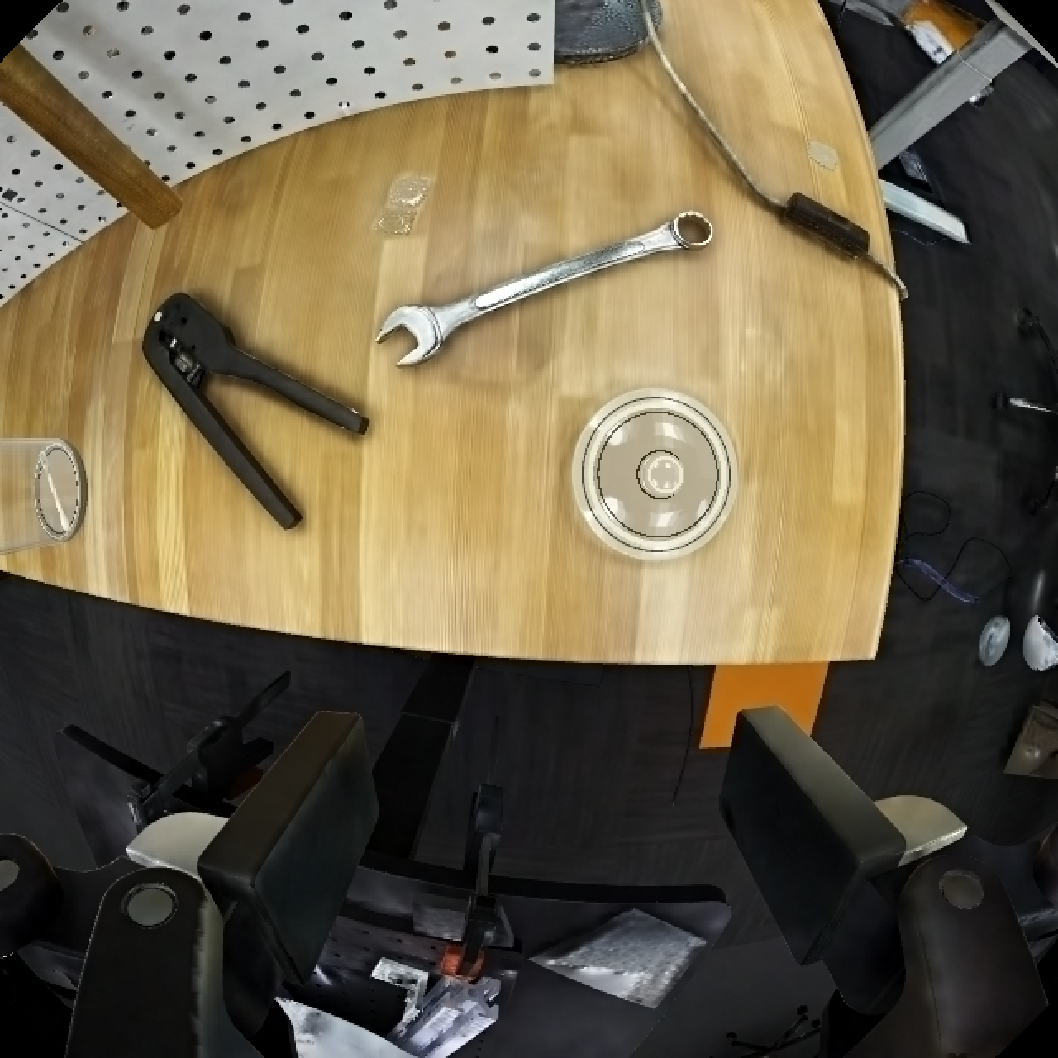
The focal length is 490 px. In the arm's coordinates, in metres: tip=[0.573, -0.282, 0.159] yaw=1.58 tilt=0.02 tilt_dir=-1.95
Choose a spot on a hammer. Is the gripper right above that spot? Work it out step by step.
Hammer: pixel (128, 179)
Spot straight below the gripper: (542, 558)
Error right in the image ≈ -0.222 m
Error up in the image ≈ 0.217 m
Image right, in the arm's axes = (cos(yaw), sin(yaw)) = (cos(1.58), sin(1.58)) = (-0.009, 1.000)
Image up, in the arm's axes = (-sin(yaw), cos(yaw)) = (-1.000, -0.009)
Move = error right × image right + error up × image up = -0.222 × (-0.009, 1.000) + 0.217 × (-1.000, -0.009) = (-0.215, -0.224) m
Goal = tip + move = (0.573, -0.282) + (-0.215, -0.224) = (0.358, -0.506) m
Distance to move = √((-0.215)² + (-0.224)²) = 0.310 m
Lined up (within 0.02 m)? 0.310 ≥ 0.02, so no
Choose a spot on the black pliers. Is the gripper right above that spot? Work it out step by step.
Black pliers: pixel (169, 339)
Spot straight below the gripper: (542, 558)
Error right in the image ≈ -0.250 m
Error up in the image ≈ 0.144 m
Image right, in the arm's axes = (cos(yaw), sin(yaw)) = (cos(1.58), sin(1.58)) = (-0.009, 1.000)
Image up, in the arm's axes = (-sin(yaw), cos(yaw)) = (-1.000, -0.009)
Move = error right × image right + error up × image up = -0.250 × (-0.009, 1.000) + 0.144 × (-1.000, -0.009) = (-0.142, -0.251) m
Goal = tip + move = (0.573, -0.282) + (-0.142, -0.251) = (0.431, -0.533) m
Distance to move = √((-0.142)² + (-0.251)²) = 0.288 m
Lined up (within 0.02 m)? 0.288 ≥ 0.02, so no
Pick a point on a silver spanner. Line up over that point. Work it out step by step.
Silver spanner: pixel (667, 237)
Spot straight below the gripper: (542, 558)
Error right in the image ≈ 0.072 m
Error up in the image ≈ 0.185 m
Image right, in the arm's axes = (cos(yaw), sin(yaw)) = (cos(1.58), sin(1.58)) = (-0.009, 1.000)
Image up, in the arm's axes = (-sin(yaw), cos(yaw)) = (-1.000, -0.009)
Move = error right × image right + error up × image up = 0.072 × (-0.009, 1.000) + 0.185 × (-1.000, -0.009) = (-0.186, 0.070) m
Goal = tip + move = (0.573, -0.282) + (-0.186, 0.070) = (0.387, -0.212) m
Distance to move = √((-0.186)² + 0.070²) = 0.199 m
Lined up before the move (within 0.02 m)? 0.199 ≥ 0.02, so no
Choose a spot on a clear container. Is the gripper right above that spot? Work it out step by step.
Clear container: pixel (647, 455)
Spot straight below the gripper: (542, 558)
Error right in the image ≈ 0.054 m
Error up in the image ≈ 0.057 m
Image right, in the arm's axes = (cos(yaw), sin(yaw)) = (cos(1.58), sin(1.58)) = (-0.009, 1.000)
Image up, in the arm's axes = (-sin(yaw), cos(yaw)) = (-1.000, -0.009)
Move = error right × image right + error up × image up = 0.054 × (-0.009, 1.000) + 0.057 × (-1.000, -0.009) = (-0.057, 0.053) m
Goal = tip + move = (0.573, -0.282) + (-0.057, 0.053) = (0.516, -0.229) m
Distance to move = √((-0.057)² + 0.053²) = 0.078 m
Lined up (within 0.02 m)? 0.078 ≥ 0.02, so no
